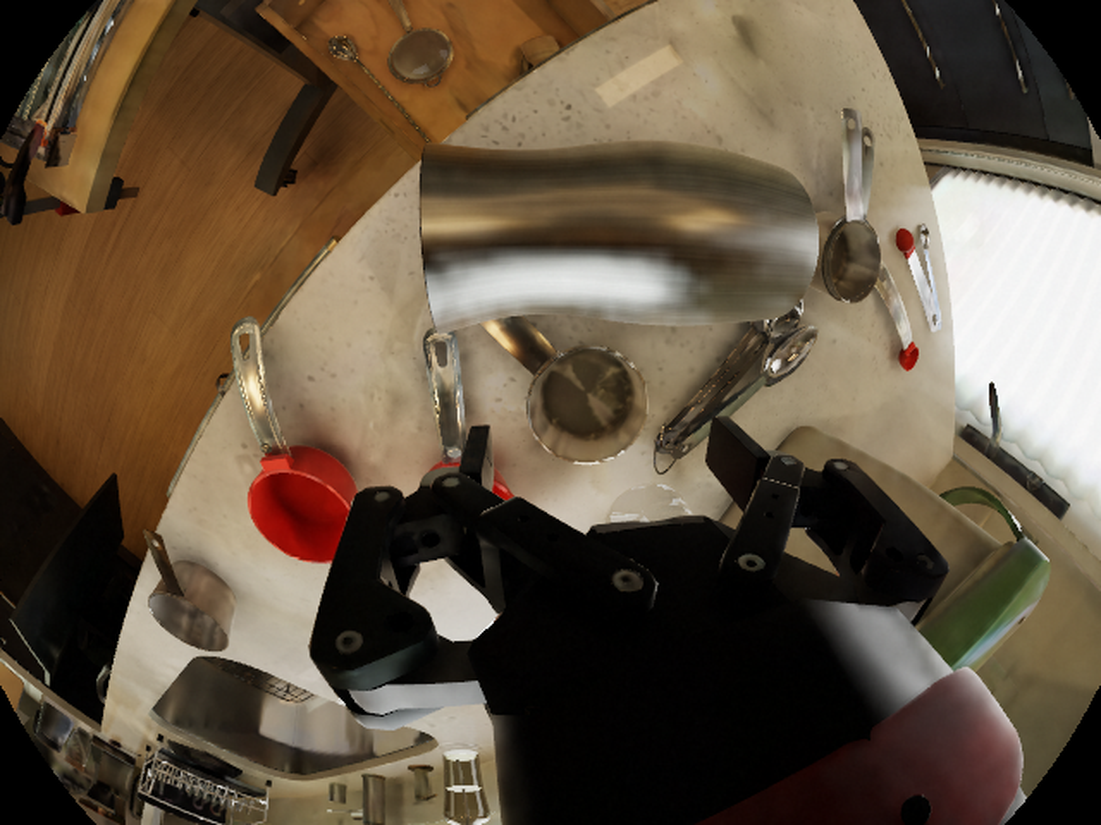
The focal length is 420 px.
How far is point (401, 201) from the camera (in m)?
0.182
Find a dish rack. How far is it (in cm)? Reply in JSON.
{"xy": [231, 769], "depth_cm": 55.5}
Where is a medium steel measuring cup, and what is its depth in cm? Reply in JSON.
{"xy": [599, 404], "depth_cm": 24.3}
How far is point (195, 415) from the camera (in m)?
1.070
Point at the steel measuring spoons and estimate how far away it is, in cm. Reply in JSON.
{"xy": [688, 425], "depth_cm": 26.6}
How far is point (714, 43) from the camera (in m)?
0.160
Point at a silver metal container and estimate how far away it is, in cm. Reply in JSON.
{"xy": [707, 236], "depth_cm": 13.4}
